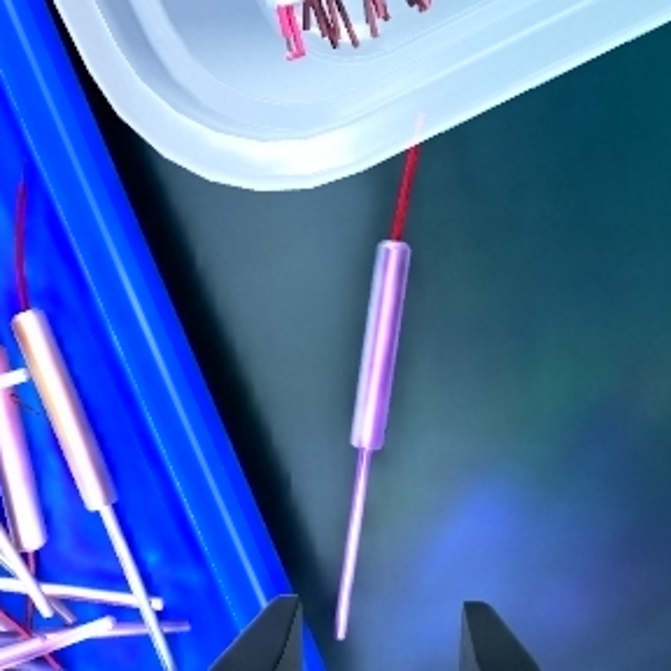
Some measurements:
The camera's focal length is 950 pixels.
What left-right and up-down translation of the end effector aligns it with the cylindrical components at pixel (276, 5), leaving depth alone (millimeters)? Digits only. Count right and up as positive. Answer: (-16, 68)
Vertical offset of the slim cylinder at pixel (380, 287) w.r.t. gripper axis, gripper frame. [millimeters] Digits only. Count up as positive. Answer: 21
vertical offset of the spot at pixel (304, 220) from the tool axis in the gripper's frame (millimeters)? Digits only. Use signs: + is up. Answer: 30
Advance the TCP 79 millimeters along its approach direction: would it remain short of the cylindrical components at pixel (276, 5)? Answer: No.
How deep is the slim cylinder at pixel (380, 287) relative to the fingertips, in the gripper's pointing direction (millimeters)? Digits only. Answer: 62
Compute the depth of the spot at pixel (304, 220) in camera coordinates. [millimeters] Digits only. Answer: 166
